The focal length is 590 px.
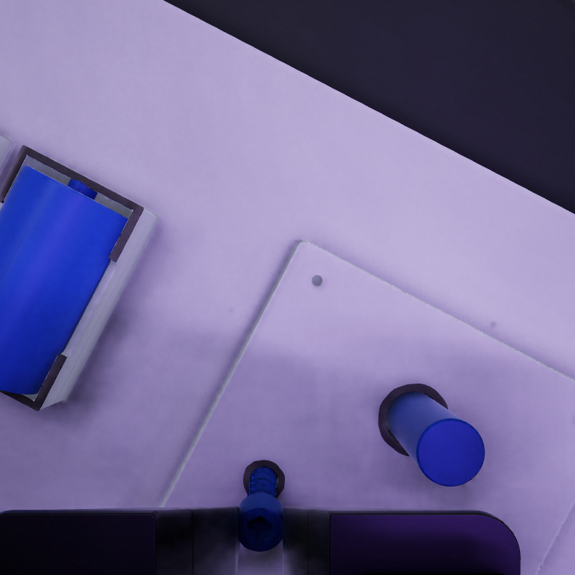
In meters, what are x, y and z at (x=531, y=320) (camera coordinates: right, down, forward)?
(0.078, 0.011, 0.188)

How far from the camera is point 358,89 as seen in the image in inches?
7.78

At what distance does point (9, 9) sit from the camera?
192 mm

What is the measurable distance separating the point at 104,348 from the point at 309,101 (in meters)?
0.102

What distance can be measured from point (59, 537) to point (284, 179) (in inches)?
5.08

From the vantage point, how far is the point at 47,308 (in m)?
0.160

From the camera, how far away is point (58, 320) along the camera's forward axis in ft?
0.537

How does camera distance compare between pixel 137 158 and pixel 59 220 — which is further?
pixel 137 158

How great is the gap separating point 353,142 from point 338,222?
26mm

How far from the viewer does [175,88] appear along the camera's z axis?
191mm

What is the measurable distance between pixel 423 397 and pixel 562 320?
0.056m

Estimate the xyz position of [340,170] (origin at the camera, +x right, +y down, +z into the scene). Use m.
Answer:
(0.017, -0.037, 0.190)

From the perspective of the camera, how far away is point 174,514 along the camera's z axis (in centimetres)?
9.7

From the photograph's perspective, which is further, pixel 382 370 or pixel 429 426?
pixel 382 370

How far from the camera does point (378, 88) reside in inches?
7.78

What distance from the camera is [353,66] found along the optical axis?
0.198 meters

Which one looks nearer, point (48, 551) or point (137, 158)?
point (48, 551)

